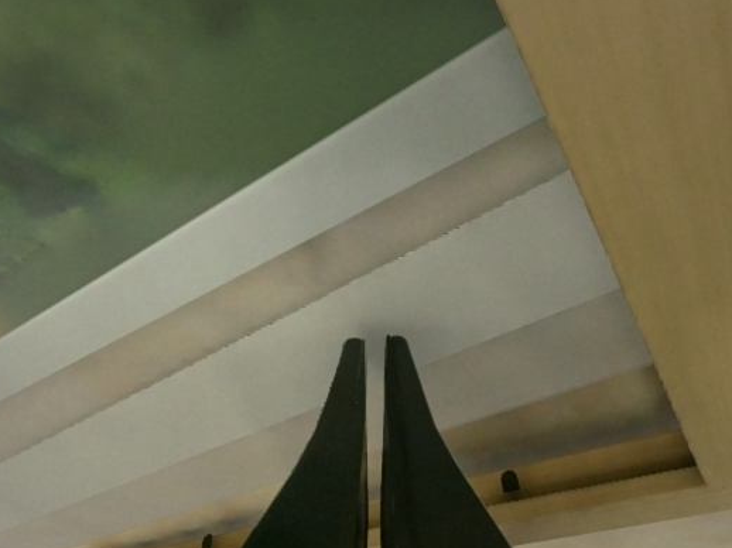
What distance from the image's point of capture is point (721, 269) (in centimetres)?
6.2

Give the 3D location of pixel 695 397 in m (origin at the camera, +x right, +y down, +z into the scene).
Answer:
(0.058, 0.022, 0.086)

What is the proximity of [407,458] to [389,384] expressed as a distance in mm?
16

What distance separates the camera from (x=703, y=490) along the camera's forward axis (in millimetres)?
120

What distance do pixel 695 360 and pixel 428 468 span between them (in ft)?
0.150

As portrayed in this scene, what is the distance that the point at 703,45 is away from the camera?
1.62 inches

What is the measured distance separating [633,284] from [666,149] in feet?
0.069

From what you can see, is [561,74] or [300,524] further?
[300,524]

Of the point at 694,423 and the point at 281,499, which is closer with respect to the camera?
the point at 281,499

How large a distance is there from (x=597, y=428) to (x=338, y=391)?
103mm

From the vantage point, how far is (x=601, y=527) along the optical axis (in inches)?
5.56

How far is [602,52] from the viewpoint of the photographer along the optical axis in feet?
0.137

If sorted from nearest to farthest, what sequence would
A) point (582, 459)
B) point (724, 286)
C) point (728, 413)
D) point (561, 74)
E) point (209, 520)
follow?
1. point (561, 74)
2. point (724, 286)
3. point (728, 413)
4. point (582, 459)
5. point (209, 520)

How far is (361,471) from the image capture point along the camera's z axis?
2.86 inches

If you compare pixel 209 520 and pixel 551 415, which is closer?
pixel 551 415

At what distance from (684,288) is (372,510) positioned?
140 millimetres

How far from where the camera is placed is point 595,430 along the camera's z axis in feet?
0.495

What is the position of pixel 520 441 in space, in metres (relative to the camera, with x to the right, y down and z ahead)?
(0.049, 0.053, 0.157)

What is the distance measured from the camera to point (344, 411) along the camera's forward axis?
0.082 meters

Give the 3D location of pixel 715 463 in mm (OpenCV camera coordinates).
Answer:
(77, 42, 108)

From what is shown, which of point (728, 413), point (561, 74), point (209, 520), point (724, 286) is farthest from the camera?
point (209, 520)

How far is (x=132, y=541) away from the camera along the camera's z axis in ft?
0.763
